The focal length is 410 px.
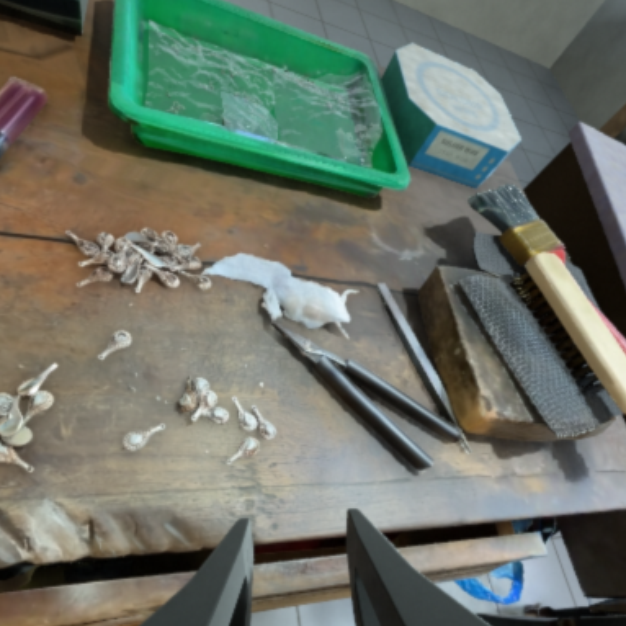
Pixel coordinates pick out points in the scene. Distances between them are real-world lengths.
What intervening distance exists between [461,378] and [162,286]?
0.689 ft

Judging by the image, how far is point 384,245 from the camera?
378 mm

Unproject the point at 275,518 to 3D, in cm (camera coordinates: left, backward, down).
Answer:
(2.1, -20.1, 11.5)

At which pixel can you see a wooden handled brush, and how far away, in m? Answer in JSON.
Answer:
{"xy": [621, 381], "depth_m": 0.291}

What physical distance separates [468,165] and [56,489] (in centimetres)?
46.1

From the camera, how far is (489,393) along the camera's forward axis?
27.6cm

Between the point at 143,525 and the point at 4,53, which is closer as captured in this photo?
the point at 143,525

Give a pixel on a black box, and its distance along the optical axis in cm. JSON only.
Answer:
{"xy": [66, 0], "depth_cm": 34.3}

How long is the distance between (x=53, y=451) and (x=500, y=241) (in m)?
0.364

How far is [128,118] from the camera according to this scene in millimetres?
295

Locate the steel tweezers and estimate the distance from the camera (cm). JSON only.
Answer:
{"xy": [417, 358], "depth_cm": 30.5}

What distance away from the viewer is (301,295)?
0.283 meters

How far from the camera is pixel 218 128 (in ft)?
1.053

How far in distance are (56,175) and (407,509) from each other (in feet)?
1.015

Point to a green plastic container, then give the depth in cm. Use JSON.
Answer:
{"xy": [129, 12], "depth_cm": 35.9}

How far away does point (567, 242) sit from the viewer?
0.641 meters

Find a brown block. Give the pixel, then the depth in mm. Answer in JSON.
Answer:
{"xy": [463, 353], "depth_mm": 293}

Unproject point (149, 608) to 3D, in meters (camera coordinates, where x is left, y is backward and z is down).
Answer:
(0.090, -0.185, 0.163)

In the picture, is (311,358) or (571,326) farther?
(571,326)

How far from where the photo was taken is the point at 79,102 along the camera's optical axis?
0.329 m

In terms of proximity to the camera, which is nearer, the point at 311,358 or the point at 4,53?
the point at 311,358

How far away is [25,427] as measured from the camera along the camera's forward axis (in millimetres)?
178
